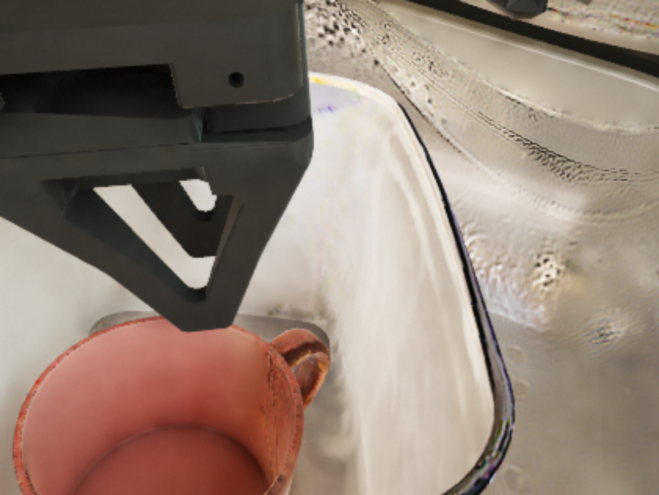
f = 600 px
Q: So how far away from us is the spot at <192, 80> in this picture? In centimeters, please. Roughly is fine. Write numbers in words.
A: nine centimetres
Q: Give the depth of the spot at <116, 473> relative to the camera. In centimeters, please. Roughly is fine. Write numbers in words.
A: twenty-two centimetres
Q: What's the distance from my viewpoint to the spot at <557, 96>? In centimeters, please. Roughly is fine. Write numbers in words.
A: twenty-nine centimetres
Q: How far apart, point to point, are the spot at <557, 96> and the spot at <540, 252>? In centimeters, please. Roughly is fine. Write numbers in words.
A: eight centimetres
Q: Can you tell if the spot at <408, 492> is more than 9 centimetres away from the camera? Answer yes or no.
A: yes
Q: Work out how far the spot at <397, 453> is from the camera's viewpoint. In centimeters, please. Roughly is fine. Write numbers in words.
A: eighteen centimetres
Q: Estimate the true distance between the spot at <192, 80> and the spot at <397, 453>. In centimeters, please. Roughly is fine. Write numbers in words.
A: fourteen centimetres
